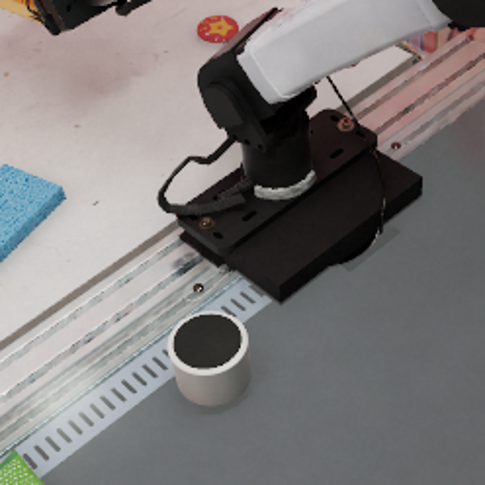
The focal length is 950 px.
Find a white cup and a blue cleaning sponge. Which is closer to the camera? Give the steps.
White cup: at (220, 358), depth ≈ 71.6 cm
Blue cleaning sponge: at (30, 196), depth ≈ 89.9 cm
Depths: 71.6 < 89.9
Closer: white cup
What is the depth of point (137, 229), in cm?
88.1
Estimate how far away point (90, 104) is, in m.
1.004
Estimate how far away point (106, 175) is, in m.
0.933
